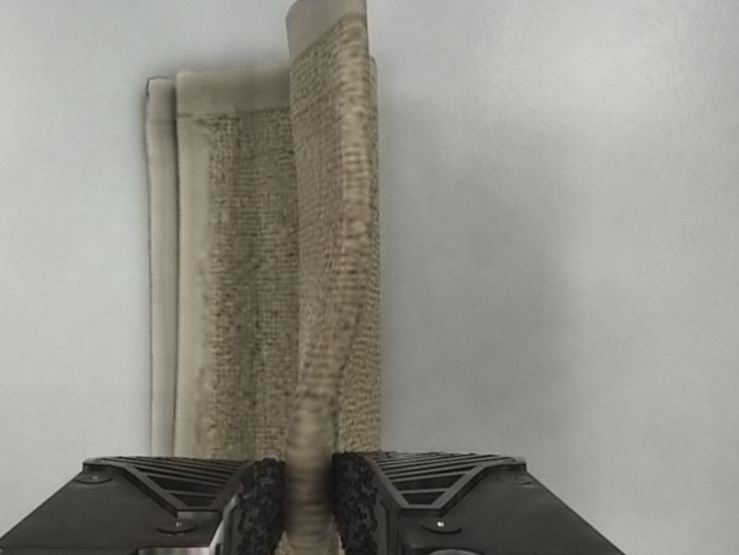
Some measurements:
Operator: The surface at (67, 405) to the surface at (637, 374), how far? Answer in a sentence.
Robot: The surface at (67, 405) and the surface at (637, 374) are 225 millimetres apart.
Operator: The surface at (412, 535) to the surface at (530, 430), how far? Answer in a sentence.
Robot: The surface at (412, 535) and the surface at (530, 430) are 198 millimetres apart.
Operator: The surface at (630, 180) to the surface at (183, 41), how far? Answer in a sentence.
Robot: The surface at (630, 180) and the surface at (183, 41) are 187 millimetres apart.
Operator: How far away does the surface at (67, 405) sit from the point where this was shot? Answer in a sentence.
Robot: The distance from the camera to the surface at (67, 405) comes out to 246 millimetres.
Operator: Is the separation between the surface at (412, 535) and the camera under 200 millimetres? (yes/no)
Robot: Yes.
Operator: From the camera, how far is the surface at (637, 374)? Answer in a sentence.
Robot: The camera sees the surface at (637, 374) at a depth of 265 millimetres.
